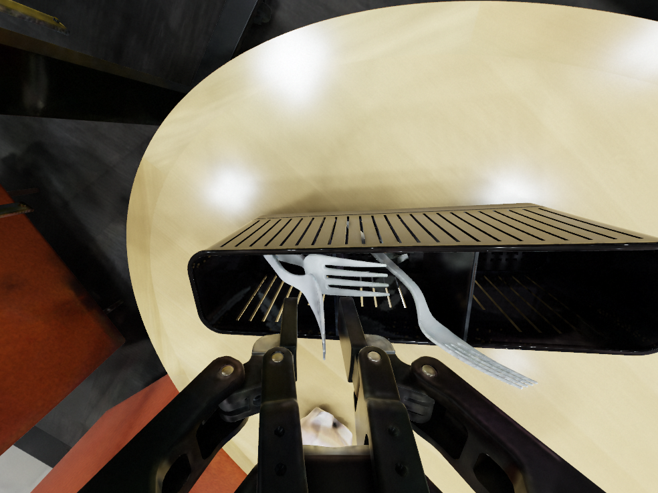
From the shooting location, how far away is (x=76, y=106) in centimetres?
35.8

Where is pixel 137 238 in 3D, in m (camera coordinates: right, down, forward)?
(-0.224, -0.009, 0.281)

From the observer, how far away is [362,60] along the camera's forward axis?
21.0 cm

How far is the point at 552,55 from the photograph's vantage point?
205mm

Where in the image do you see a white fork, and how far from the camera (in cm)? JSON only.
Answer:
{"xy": [311, 290], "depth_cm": 16.5}

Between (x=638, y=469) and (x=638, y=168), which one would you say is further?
(x=638, y=469)

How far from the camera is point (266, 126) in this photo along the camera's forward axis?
0.231 m

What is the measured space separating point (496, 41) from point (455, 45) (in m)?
0.027

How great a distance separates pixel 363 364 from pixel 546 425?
0.356 meters

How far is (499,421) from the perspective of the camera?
86 mm

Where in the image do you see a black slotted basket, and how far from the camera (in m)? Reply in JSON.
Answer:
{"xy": [495, 294], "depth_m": 0.211}

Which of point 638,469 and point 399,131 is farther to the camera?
point 638,469

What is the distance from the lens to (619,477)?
0.346m

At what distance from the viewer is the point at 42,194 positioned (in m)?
0.874

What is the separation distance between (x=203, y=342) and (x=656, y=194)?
0.453m

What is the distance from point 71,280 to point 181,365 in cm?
75.4

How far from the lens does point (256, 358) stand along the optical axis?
106 millimetres

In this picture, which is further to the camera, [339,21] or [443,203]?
[443,203]

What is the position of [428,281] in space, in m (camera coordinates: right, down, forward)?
(0.079, 0.029, 0.232)
